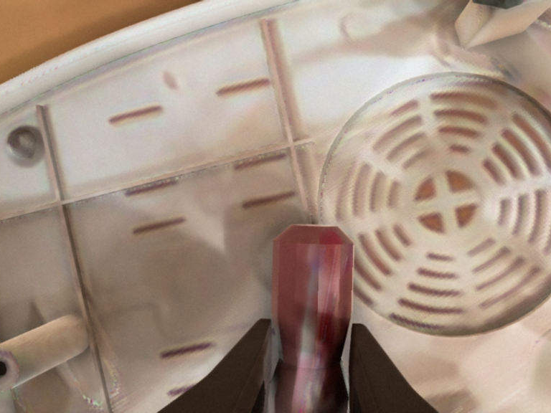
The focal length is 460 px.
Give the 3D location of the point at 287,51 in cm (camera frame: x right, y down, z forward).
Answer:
(0.3, -4.5, 13.2)

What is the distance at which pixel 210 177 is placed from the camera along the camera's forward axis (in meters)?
0.13

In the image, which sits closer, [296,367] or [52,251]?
[296,367]

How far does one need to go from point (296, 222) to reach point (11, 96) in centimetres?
9.0

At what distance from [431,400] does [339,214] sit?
2.26 inches

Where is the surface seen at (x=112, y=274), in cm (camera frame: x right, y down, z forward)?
(-4.7, 2.0, 13.5)

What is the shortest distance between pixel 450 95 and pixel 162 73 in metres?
0.08

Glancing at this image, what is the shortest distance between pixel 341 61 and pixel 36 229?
102mm

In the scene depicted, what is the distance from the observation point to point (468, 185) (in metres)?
0.13

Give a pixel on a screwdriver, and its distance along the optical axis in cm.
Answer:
(323,325), 10.8 cm

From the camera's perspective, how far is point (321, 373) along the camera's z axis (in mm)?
110

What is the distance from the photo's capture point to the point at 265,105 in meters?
0.13

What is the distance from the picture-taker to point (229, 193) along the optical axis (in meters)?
0.13

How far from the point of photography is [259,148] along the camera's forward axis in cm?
13.2

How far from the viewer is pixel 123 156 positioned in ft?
0.45

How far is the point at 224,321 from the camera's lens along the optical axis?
0.432 feet

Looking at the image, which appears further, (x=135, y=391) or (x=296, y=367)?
(x=135, y=391)
